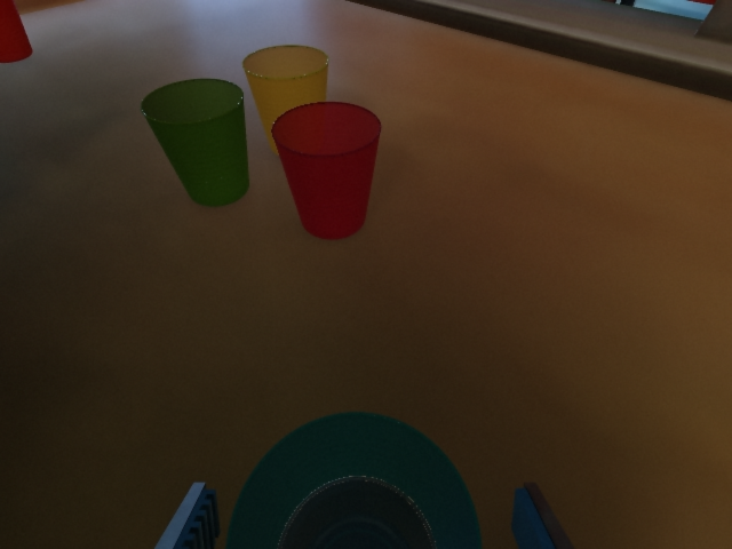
Q1. Not the pixel distance, the real one: how far is the green plastic cup at <205, 140> from the red plastic cup at <344, 150>? (Unit: centimeters)
A1. Best guess: 10.4 cm.

Q2. From the camera's point of view, how much farther is pixel <556, 49> than pixel <178, 245>? (Unit: centimeters)
A2. It's 28.0 cm deeper.

Q3. how far between pixel <556, 49> and pixel <647, 311>
(Unit: centimeters)
A3. Roughly 48.2 cm.

Q4. please estimate depth for the green plastic cup at <205, 140>
(Unit: centimeters)
A4. Roughly 31.2 cm from the viewpoint.

Q5. Tell me how far into the scene pixel <200, 372> sits, measured from the camera. (Unit: centimeters)
A5. 25.9 cm or so.

Q6. Guess how far the red plastic cup at <344, 150> is from the lens. (Unit: centimeters)
A6. Close to 34.2 cm.

Q7. Camera distance of pixel <729, 333>? (Unit: centimeters)
A7. I'd estimate 27.7 cm.

